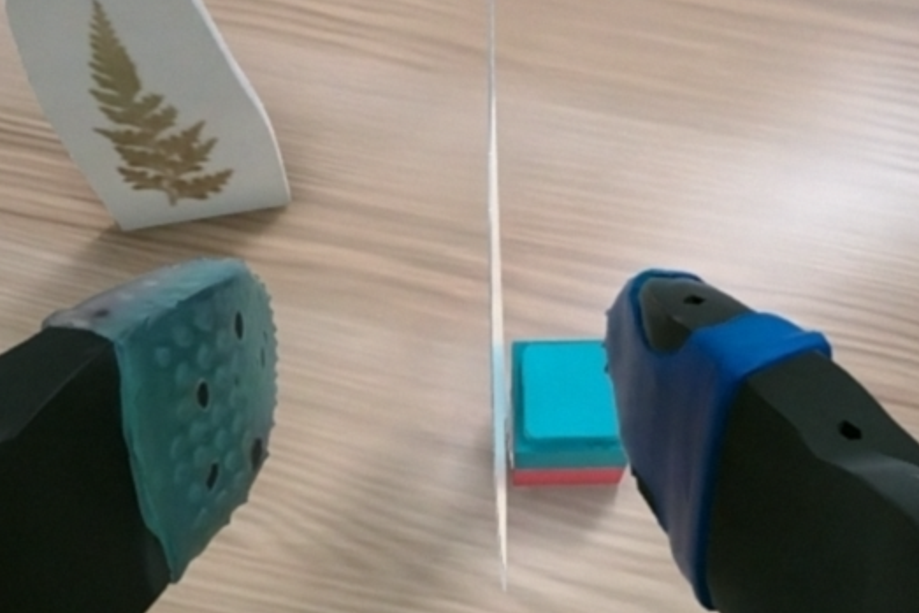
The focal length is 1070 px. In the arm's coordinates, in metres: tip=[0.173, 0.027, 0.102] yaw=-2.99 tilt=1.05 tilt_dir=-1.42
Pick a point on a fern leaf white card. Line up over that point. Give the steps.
Fern leaf white card: at (88, 43)
Spot straight below the gripper: (482, 559)
Offset right in the picture ~ -0.100 m
Offset up in the picture ~ 0.115 m
Picture right, in the arm's axes = (cos(yaw), sin(yaw)) = (cos(-2.99), sin(-2.99)) = (-0.989, -0.151)
Picture up, in the arm's axes = (-sin(yaw), cos(yaw)) = (0.151, -0.989)
Move = offset right * picture right + offset up * picture up = -0.100 * (-0.989, -0.151) + 0.115 * (0.151, -0.989) = (0.116, -0.099) m
Goal = tip + move = (0.173, 0.027) + (0.116, -0.099) = (0.289, -0.072) m
Length of the move = sqrt(0.116**2 + (-0.099)**2) = 0.153 m
Lined up before moving (within 0.02 m)? 0.153 >= 0.02, so no
